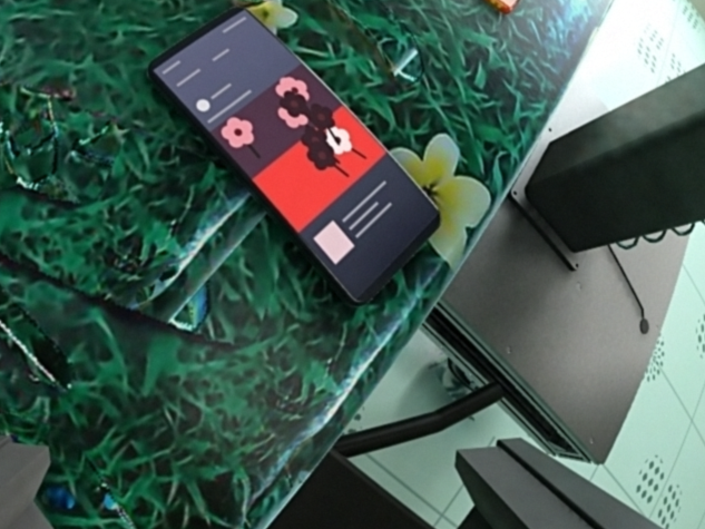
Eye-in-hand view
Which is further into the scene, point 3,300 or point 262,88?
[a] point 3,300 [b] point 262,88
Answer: b
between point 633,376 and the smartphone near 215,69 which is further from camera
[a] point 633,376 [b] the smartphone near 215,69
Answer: a
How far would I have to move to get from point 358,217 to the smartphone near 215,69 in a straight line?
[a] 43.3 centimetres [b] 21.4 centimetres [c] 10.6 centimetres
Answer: c
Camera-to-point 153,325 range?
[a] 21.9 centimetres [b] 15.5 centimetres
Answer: a
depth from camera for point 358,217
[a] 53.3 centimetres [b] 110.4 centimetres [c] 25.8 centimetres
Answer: c
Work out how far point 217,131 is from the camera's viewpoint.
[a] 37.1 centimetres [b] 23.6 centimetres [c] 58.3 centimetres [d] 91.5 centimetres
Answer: b
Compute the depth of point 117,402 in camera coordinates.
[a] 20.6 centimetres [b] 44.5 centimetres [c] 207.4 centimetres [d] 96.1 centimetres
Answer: a
